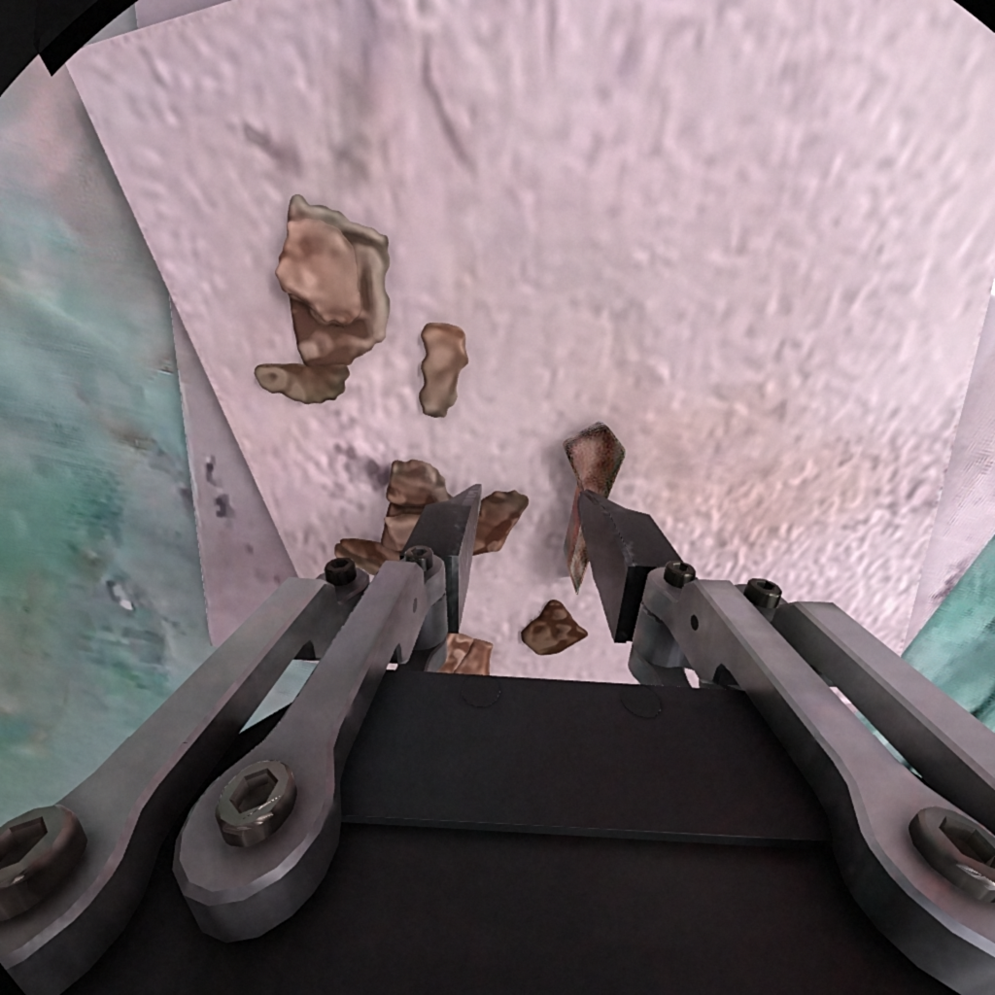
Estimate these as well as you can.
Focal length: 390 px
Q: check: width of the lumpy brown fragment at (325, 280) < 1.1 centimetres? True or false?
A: false
